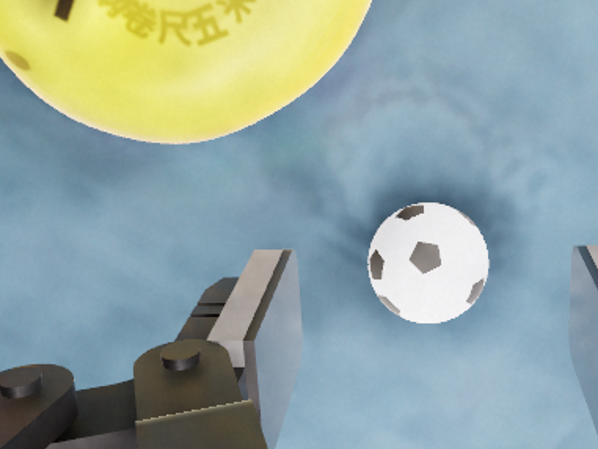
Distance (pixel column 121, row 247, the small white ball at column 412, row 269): 0.064 meters
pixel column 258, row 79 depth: 0.139 meters
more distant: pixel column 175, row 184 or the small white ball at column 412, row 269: pixel column 175, row 184
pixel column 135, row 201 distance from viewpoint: 0.187 meters
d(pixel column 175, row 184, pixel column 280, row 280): 0.050 meters
